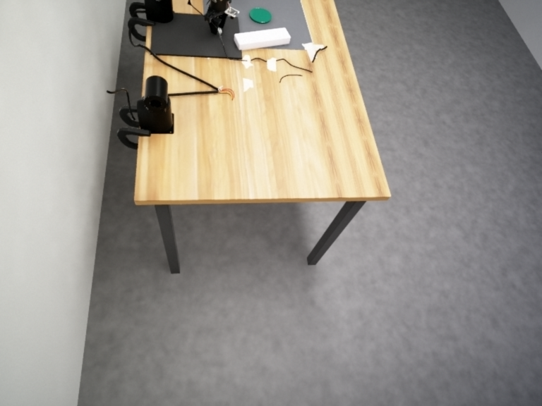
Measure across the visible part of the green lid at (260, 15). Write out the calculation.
Physical size ~ 8.8 cm
Edges: (249, 15), (271, 15)
Size in pixels = 271 - 249 = 22 px
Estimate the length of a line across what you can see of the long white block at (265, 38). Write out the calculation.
Physical size ~ 20.3 cm
Edges: (235, 42), (289, 35)
Size in pixels = sqrt((289 - 235)**2 + (42 - 35)**2) = 54 px
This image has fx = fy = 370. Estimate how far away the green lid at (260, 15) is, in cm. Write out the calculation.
Depth = focal length * physical size / size in pixels = 370 * 8.8 / 22 = 148.0 cm
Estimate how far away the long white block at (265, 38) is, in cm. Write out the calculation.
Depth = focal length * physical size / size in pixels = 370 * 20.3 / 54 = 139.1 cm
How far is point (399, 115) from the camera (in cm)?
234.2
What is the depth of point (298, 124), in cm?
119.8
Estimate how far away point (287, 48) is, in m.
1.366
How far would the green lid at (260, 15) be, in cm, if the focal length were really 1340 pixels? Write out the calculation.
Depth = focal length * physical size / size in pixels = 1340 * 8.8 / 22 = 536.0 cm
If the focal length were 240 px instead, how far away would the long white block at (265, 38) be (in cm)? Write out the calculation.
Depth = focal length * physical size / size in pixels = 240 * 20.3 / 54 = 90.2 cm
